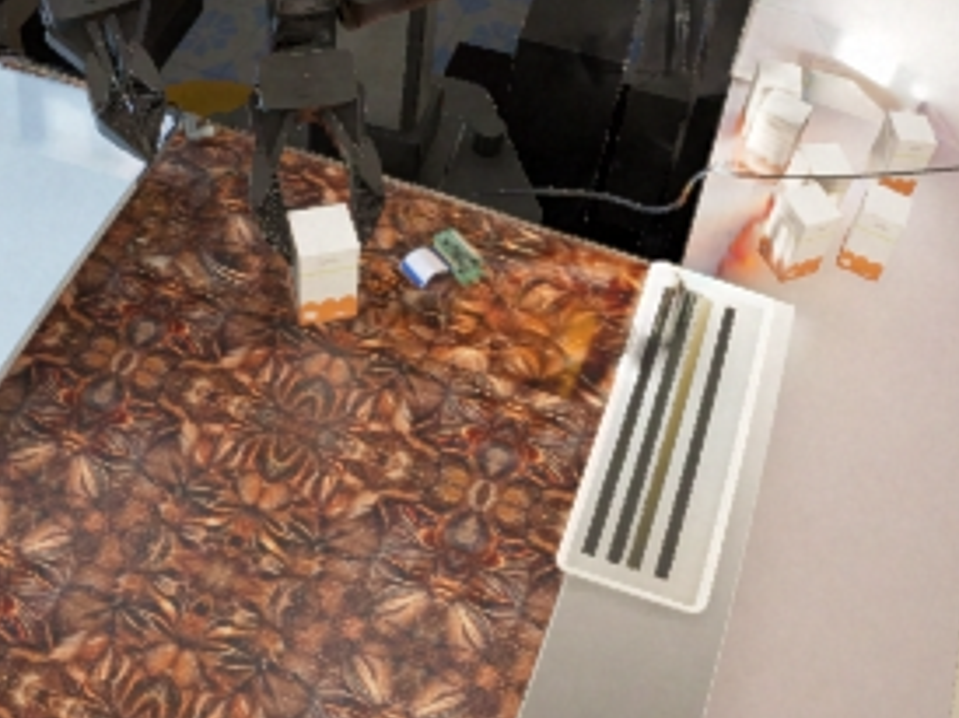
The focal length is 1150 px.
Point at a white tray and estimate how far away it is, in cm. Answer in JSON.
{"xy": [729, 404], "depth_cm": 100.0}
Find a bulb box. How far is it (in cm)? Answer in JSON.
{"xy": [866, 250], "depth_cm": 115.8}
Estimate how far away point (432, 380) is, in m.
0.986
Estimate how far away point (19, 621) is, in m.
0.788
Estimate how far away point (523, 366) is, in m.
1.007
